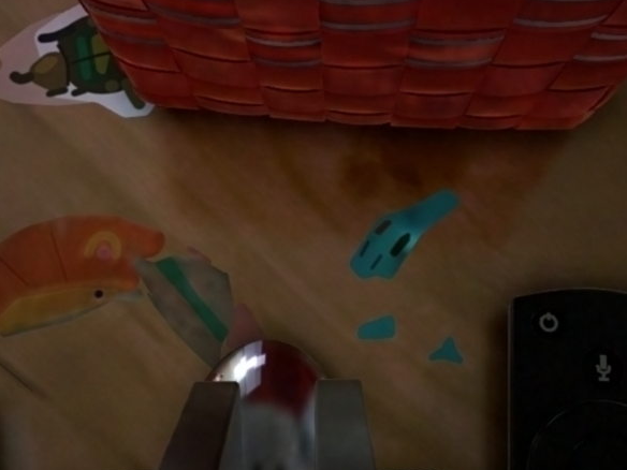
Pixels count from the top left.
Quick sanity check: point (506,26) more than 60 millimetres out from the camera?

Yes

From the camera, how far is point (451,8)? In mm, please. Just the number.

123

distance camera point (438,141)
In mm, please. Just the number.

187

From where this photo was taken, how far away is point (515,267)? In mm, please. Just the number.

179

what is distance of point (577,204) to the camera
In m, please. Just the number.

0.183

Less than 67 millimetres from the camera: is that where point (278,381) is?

No

